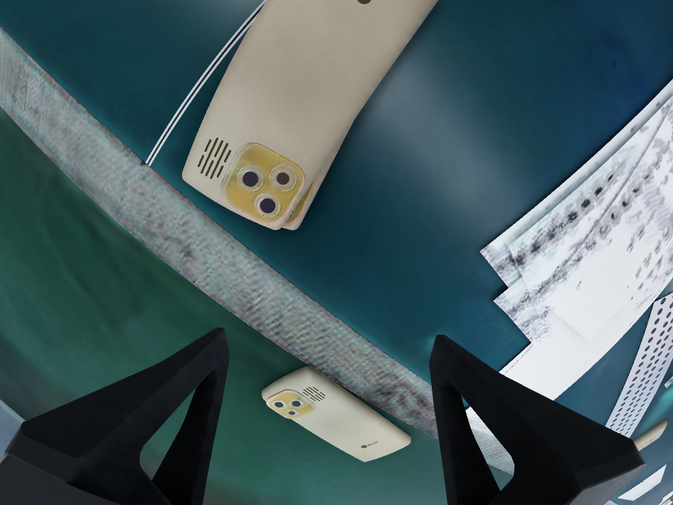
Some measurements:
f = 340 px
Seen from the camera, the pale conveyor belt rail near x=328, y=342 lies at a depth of 21 cm.
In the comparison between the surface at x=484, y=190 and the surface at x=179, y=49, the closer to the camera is the surface at x=179, y=49.
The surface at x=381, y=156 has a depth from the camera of 16 cm.
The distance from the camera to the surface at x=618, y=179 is 15 cm.
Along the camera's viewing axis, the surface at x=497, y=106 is 14 cm out.
